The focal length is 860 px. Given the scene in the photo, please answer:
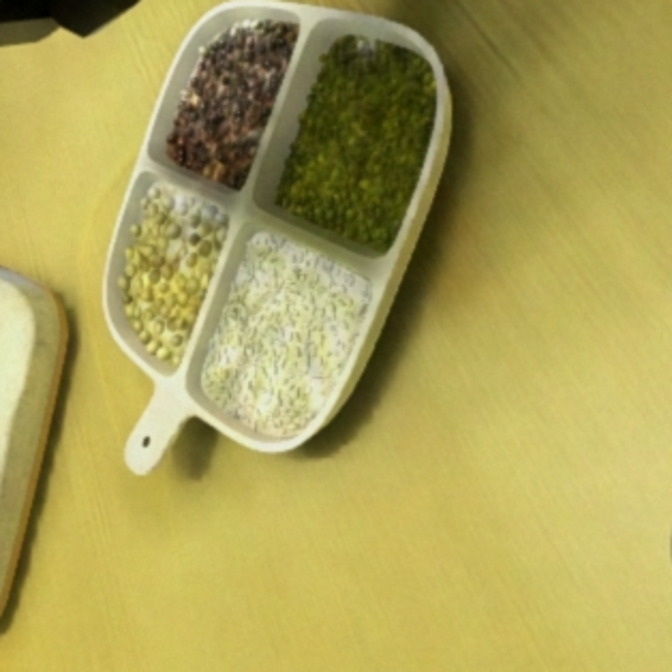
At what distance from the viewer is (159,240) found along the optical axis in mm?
374

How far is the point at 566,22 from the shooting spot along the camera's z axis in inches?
10.82

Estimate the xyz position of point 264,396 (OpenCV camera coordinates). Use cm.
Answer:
(-2.9, 2.2, 32.4)

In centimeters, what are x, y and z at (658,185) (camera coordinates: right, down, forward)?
(8.8, -4.3, 25.2)

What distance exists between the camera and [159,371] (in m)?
0.360

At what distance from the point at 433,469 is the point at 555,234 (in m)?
0.084

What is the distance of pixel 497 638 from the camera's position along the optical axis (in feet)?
0.881

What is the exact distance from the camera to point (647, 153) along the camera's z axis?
0.254 m

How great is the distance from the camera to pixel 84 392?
42.7cm

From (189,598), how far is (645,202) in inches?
9.14

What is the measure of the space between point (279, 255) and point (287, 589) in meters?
0.124

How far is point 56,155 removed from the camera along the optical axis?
1.558 ft

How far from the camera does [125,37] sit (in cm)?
44.1

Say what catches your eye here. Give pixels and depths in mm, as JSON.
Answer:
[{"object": "white divided dish", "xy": [326, 24], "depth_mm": 320}, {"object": "rice grains", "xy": [230, 349], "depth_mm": 337}, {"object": "mung beans", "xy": [292, 191], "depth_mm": 330}]
